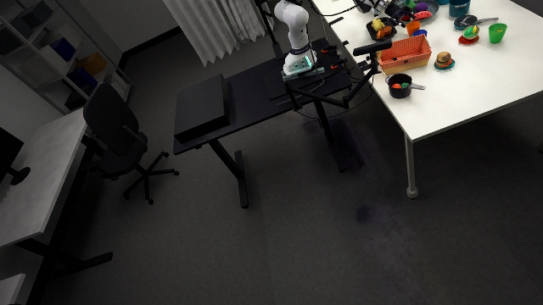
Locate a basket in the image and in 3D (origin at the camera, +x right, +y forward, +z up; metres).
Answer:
(415, 58), at (0.777, 1.648, 0.507)

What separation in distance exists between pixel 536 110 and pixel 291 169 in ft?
5.911

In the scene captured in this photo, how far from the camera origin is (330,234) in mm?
2130

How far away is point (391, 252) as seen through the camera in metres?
1.912

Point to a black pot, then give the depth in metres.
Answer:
(397, 78), 1.636 metres

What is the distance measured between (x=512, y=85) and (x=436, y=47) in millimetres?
483

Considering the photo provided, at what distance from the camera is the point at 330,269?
1982 millimetres

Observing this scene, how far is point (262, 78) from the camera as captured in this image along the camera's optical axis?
84.00 inches

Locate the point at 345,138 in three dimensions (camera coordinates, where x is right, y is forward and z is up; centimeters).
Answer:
(63.3, 260.0, 11.9)

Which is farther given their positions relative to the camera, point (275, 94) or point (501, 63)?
point (275, 94)

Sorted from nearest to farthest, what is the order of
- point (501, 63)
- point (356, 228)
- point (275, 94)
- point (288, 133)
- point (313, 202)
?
point (501, 63), point (275, 94), point (356, 228), point (313, 202), point (288, 133)

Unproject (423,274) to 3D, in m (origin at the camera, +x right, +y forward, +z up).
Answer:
(0.886, 1.774, -0.708)

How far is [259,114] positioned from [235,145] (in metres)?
1.215

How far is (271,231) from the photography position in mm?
2315

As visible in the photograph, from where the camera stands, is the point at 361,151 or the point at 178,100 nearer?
the point at 178,100

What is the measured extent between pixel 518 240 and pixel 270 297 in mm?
1501

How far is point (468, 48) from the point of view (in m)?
1.658

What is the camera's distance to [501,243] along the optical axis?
1.726 m

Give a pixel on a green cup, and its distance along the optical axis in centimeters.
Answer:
(492, 37), 158.5 centimeters

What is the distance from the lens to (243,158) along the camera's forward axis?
114.60 inches
